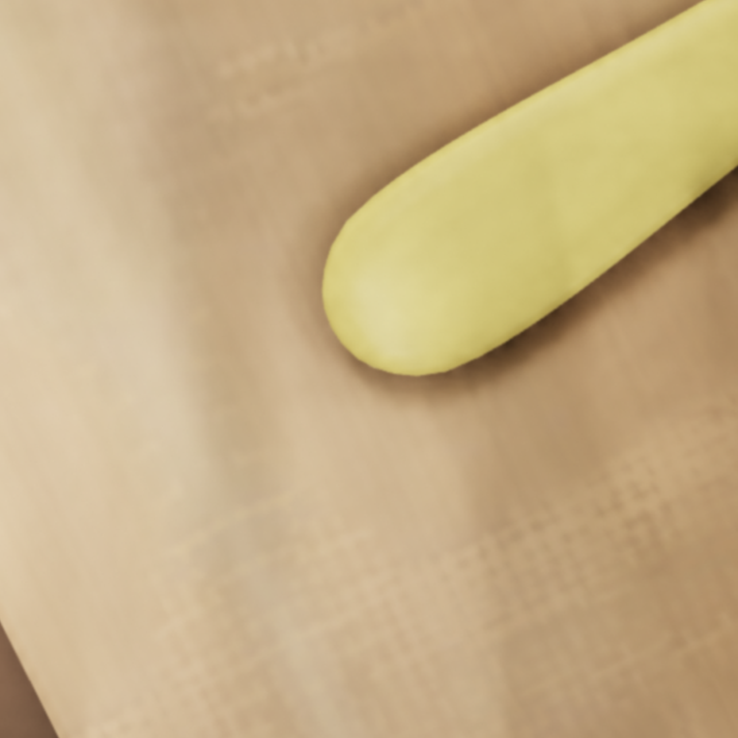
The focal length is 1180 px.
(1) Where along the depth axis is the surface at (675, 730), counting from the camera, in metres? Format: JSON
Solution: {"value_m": 0.137}
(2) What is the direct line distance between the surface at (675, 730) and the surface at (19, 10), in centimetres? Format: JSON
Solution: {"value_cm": 11.3}
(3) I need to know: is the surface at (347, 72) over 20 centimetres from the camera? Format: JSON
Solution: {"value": false}
